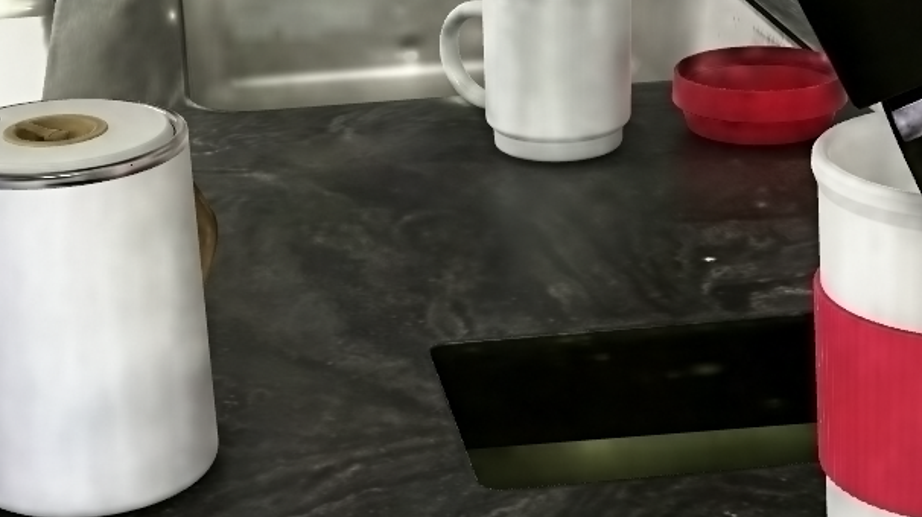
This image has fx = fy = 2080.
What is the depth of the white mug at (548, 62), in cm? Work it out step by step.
Real span ≈ 10.7 cm
Opposite edges: (441, 62), (631, 62)
Apparent span = 631 − 441 = 190 px
Depth = focal length × real span ÷ apparent span = 2080 × 10.7 ÷ 190 = 117.1 cm
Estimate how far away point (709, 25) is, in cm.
150.9
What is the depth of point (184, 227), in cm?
72.8
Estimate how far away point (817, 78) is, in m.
1.148
